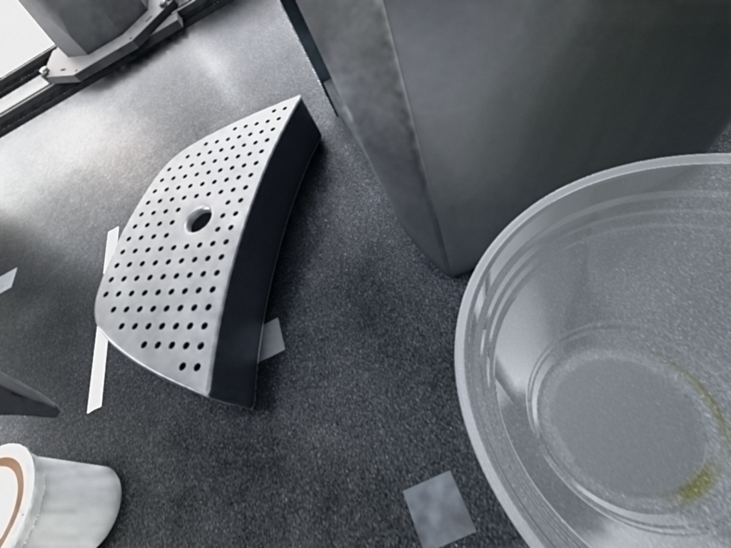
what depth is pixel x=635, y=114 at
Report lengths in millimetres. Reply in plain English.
Measured from the camera, pixel x=635, y=114 is 111 millimeters away.

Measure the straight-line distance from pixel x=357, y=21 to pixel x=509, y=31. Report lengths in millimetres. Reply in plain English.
The distance from pixel x=357, y=21 to pixel x=509, y=31 is 33 millimeters.

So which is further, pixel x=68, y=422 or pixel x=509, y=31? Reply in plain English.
Of pixel x=68, y=422 and pixel x=509, y=31, the camera is farther from pixel x=68, y=422.

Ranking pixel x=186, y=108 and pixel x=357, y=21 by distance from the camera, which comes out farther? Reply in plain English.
Between pixel x=186, y=108 and pixel x=357, y=21, the object deeper in the scene is pixel x=186, y=108.

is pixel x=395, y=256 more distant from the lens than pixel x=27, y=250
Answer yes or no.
no

